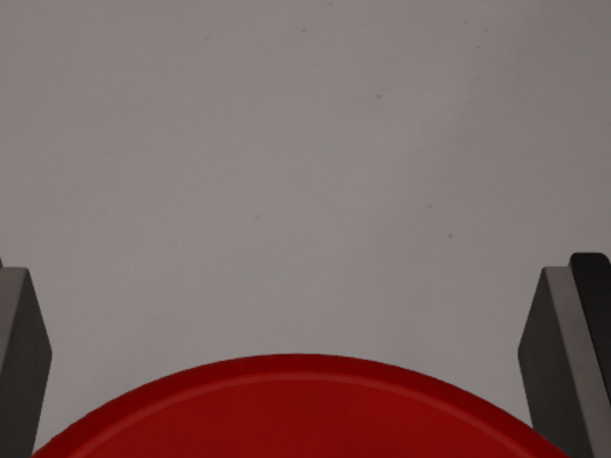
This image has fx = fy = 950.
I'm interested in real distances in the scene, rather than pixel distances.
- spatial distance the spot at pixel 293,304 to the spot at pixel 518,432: 23.4 centimeters.
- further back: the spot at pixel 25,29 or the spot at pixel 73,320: The spot at pixel 25,29.
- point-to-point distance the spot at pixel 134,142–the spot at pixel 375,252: 9.5 centimeters.
